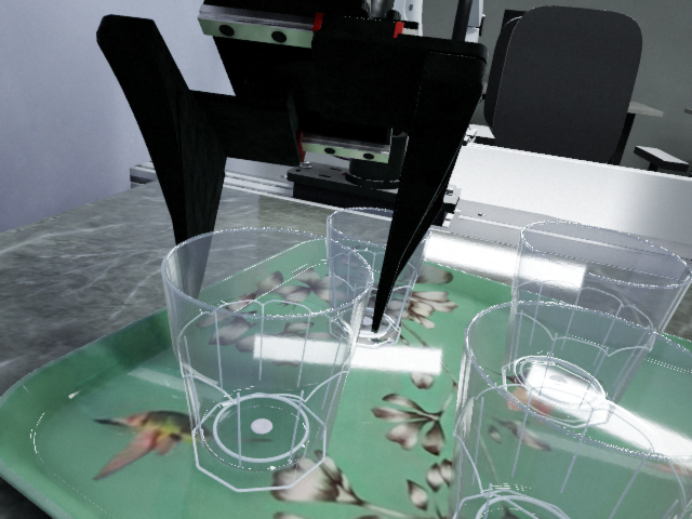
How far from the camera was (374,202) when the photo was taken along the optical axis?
585 mm

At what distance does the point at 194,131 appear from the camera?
8.77 inches

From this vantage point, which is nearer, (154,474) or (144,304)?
(154,474)

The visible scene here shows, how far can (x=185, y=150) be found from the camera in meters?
0.216

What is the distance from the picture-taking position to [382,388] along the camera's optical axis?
0.287 m

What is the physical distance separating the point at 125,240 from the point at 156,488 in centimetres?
28.3

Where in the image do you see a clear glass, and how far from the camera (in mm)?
(231, 291), 243 mm

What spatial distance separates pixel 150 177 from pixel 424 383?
0.491 metres

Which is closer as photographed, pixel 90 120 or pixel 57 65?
pixel 57 65

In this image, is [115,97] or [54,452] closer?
[54,452]

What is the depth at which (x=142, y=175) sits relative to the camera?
0.652 m

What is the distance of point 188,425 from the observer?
0.245m

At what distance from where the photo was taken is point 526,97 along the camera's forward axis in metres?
1.889

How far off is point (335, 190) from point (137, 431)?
1.309ft

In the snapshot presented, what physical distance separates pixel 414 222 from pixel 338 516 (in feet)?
0.405

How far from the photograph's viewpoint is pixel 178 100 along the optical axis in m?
0.204

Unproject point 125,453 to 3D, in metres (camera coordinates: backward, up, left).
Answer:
(-0.226, -0.086, 0.097)

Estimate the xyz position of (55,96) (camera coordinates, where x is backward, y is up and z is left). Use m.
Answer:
(-0.524, 0.166, 0.297)
